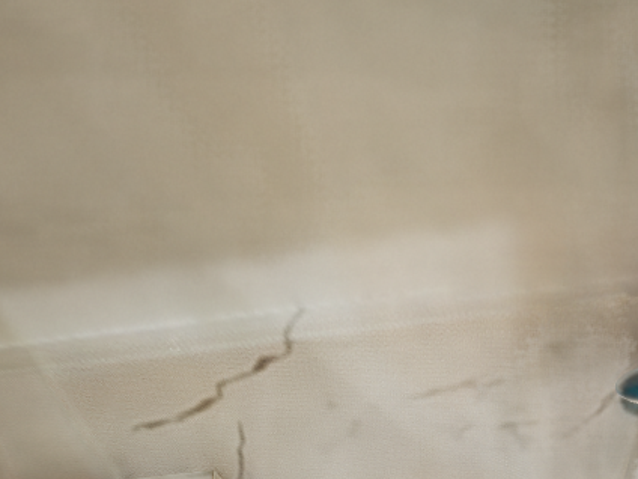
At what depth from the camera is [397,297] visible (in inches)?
18.71

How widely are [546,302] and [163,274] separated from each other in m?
0.238

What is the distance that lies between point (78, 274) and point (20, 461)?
0.283m

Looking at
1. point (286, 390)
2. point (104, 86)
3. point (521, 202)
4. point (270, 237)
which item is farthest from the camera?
point (286, 390)

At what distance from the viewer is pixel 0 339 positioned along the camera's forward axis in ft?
1.711

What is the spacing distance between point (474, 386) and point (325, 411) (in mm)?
119

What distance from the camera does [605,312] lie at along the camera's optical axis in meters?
0.482

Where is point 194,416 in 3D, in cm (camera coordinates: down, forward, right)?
(13.8, 60.1, -9.5)

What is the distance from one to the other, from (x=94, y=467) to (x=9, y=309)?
0.237 m

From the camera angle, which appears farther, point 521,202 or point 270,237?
point 270,237

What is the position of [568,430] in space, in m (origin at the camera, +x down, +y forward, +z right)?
(0.159, 0.613, 0.208)

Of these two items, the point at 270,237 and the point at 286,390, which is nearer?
the point at 270,237

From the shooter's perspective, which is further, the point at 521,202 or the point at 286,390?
the point at 286,390

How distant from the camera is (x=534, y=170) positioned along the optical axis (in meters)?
0.387

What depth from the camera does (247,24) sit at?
0.330 meters

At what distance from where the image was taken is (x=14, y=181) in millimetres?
408

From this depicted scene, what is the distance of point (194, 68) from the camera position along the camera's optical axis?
349 millimetres

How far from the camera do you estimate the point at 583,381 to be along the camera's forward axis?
551 millimetres

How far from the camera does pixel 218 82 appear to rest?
0.354 meters

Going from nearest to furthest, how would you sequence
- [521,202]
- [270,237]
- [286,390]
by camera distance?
[521,202], [270,237], [286,390]

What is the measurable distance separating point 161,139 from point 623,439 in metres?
0.469

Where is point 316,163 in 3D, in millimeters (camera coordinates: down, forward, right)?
(-38, 390, 0)

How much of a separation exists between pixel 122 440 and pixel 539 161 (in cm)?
42.2
